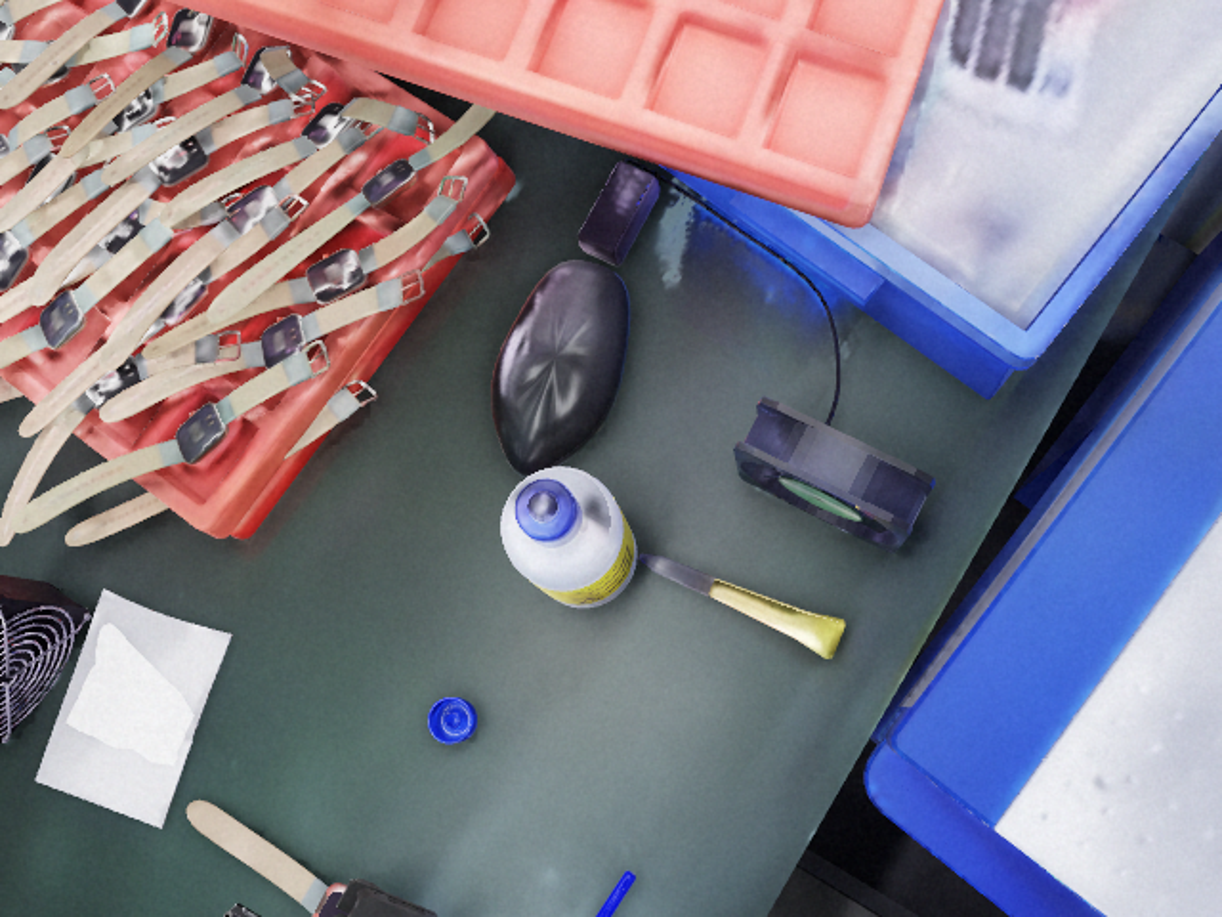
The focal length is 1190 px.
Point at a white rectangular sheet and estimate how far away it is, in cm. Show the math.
Location: (126, 703)
Edges: (117, 748), (150, 664)
Apparent size = sqrt((150 - 117)^2 + (748 - 664)^2) = 90 px
Physical size: about 6.7 cm
Distance = focal length * physical size / apparent size = 1190 * 6.7 / 90 = 88.6 cm
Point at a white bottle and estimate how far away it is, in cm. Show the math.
Location: (587, 579)
Edges: (529, 579), (612, 495)
Apparent size = sqrt((612 - 529)^2 + (579 - 495)^2) = 118 px
Physical size: about 7.6 cm
Distance = focal length * physical size / apparent size = 1190 * 7.6 / 118 = 76.6 cm
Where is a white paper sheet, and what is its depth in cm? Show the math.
Location: (113, 782)
Edges: (98, 803), (166, 615)
Apparent size = sqrt((166 - 98)^2 + (803 - 615)^2) = 200 px
Physical size: about 14.8 cm
Distance = focal length * physical size / apparent size = 1190 * 14.8 / 200 = 88.1 cm
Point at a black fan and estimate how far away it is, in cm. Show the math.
Location: (797, 449)
Edges: (748, 433), (916, 517)
Apparent size = sqrt((916 - 748)^2 + (517 - 433)^2) = 188 px
Physical size: about 12.0 cm
Distance = focal length * physical size / apparent size = 1190 * 12.0 / 188 = 76.0 cm
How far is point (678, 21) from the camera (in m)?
0.734
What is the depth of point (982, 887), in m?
0.806
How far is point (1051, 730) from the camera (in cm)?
77.9
